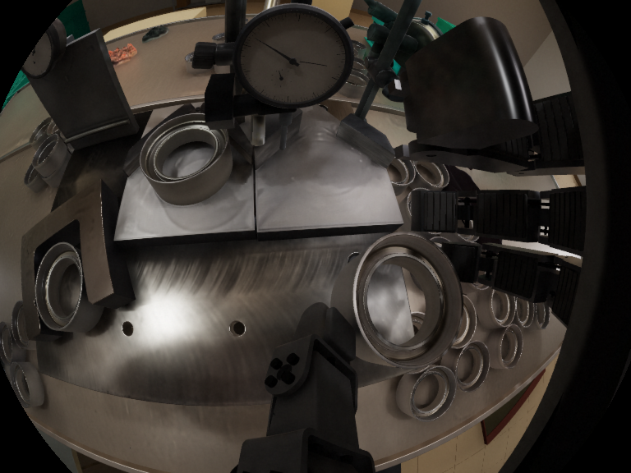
> How far away from the viewer does the spot at (x=103, y=149) sit? (Unit: cm) Digits only.
17.6
> From where this photo was taken, how far away is the spot at (x=299, y=250)? (Unit: cm) Digits only.
17.8
> The piled ring seen at (x=64, y=153) and the silver metal ring seen at (x=449, y=288): which one is nearer to the camera?
silver metal ring
> i need the depth for the spot at (x=490, y=291)
(Unit: cm) Digits only.
26.5
> Distance from camera: which is greater, the spot at (x=370, y=425) or the spot at (x=172, y=254)?
spot at (x=370, y=425)
